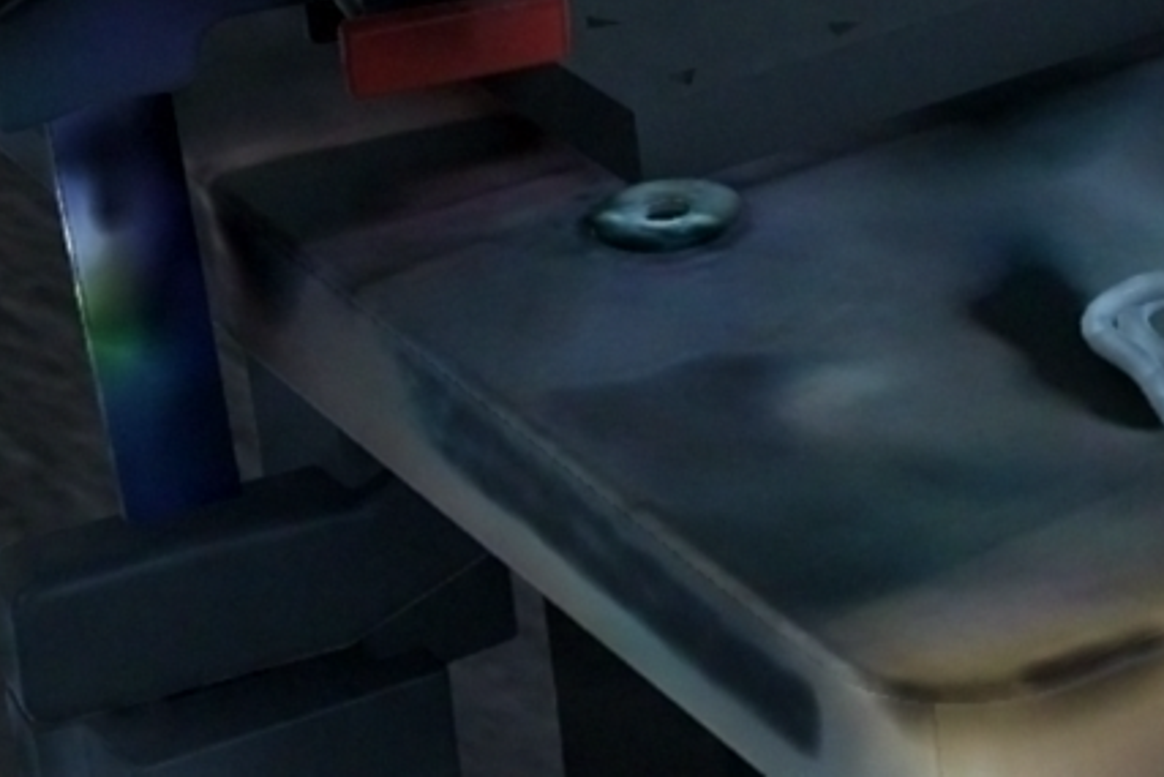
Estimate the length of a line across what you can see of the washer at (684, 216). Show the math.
True size: about 2.1 cm
Edge pixels: (589, 216), (741, 216)
Size in the image = 741 - 589 = 152 px
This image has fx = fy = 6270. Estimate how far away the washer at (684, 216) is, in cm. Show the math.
Distance = focal length * true size / size in the image = 6270 * 2.1 / 152 = 86.6 cm
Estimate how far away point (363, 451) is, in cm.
89.9
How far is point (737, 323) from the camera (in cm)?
82.4
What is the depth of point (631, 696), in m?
1.128
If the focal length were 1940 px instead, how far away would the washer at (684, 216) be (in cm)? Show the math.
Distance = focal length * true size / size in the image = 1940 * 2.1 / 152 = 26.8 cm
